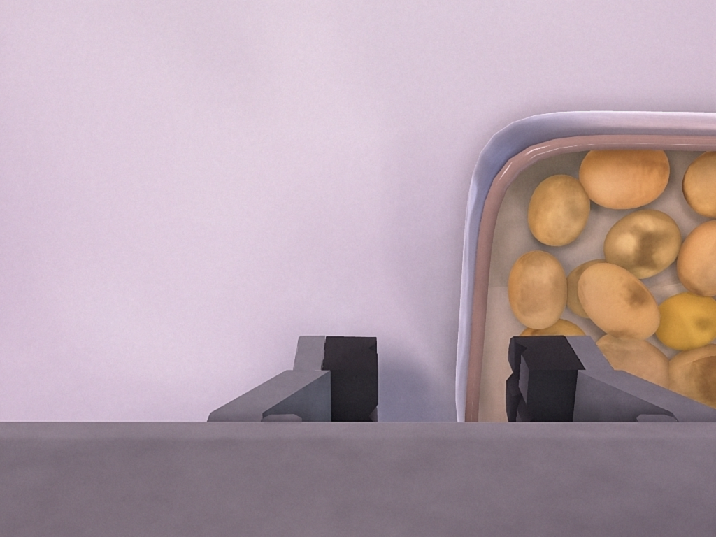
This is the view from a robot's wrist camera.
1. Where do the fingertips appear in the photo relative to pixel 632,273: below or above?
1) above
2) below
2) below
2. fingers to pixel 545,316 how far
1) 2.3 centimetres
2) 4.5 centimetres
2) 4.5 centimetres
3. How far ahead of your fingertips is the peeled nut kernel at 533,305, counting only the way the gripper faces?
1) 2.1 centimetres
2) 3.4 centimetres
2) 3.4 centimetres
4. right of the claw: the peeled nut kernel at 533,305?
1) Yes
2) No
1) Yes
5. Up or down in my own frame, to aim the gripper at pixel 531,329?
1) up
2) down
2) down
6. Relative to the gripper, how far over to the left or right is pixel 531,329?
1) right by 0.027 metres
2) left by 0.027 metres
1) right by 0.027 metres
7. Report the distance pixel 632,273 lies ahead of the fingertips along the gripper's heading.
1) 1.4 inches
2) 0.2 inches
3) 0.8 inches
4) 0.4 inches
1) 1.4 inches
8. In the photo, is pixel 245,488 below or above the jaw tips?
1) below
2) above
1) below
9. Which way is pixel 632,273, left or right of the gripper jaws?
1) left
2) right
2) right
